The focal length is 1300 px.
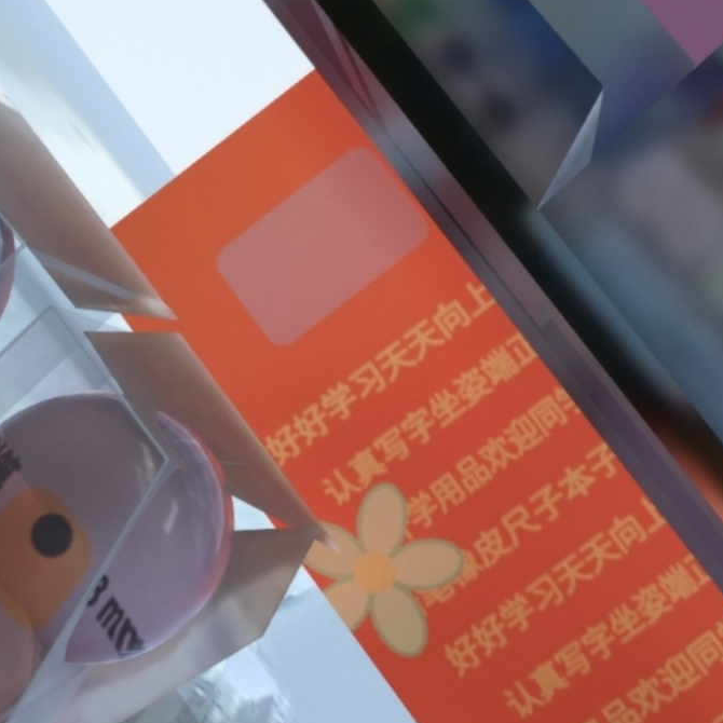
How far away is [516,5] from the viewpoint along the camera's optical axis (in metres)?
0.237

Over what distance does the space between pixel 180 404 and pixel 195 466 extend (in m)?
0.041

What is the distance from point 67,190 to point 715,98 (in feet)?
0.684

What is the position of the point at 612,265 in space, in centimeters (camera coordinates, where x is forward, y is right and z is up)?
(23.4, 4.5, 1.7)

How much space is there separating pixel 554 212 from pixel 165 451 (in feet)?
0.357

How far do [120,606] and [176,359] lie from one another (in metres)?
0.101

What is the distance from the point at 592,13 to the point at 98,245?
0.149m

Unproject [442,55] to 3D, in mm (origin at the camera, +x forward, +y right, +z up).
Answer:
(238, 15, 56)

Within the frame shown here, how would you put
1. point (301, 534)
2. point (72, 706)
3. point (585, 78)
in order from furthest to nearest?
point (301, 534)
point (72, 706)
point (585, 78)

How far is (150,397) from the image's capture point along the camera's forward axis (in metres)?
0.318

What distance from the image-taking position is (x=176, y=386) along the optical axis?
1.160 ft

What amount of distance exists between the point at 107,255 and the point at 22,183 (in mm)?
42

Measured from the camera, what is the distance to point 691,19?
43.2 centimetres

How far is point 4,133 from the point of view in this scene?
0.355 m

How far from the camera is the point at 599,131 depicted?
0.302 metres

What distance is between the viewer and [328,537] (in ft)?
1.316

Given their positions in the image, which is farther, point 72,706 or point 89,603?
point 72,706

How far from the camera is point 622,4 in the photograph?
304mm

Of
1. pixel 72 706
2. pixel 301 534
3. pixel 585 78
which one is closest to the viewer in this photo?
pixel 585 78

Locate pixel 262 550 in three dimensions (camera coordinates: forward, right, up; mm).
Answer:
(362, -27, -52)

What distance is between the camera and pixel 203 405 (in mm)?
369

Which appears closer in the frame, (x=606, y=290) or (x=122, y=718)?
(x=606, y=290)

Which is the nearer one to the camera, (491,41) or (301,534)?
(491,41)
